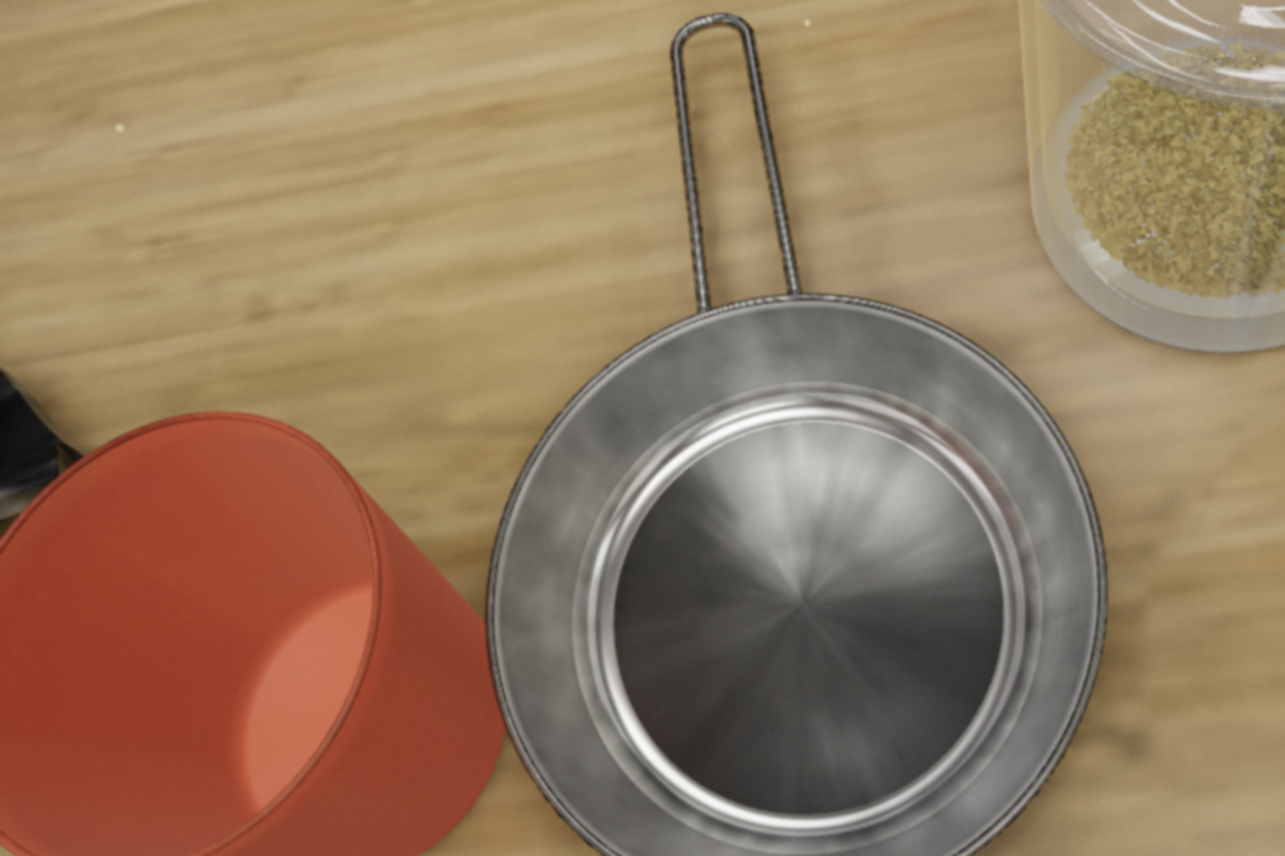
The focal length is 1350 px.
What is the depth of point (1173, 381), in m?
0.291
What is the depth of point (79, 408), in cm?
34.2
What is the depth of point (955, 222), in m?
0.319
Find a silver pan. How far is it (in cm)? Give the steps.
Position in the image: (872, 526)
Opposite edges: (565, 406), (1108, 600)
Size in pixels = √((1108 - 565)² + (600 - 406)²) = 577 px
Real size ≈ 11.6 cm
Distance from the camera = focal length · real size / size in pixels = 1350 · 11.6 / 577 = 27.1 cm
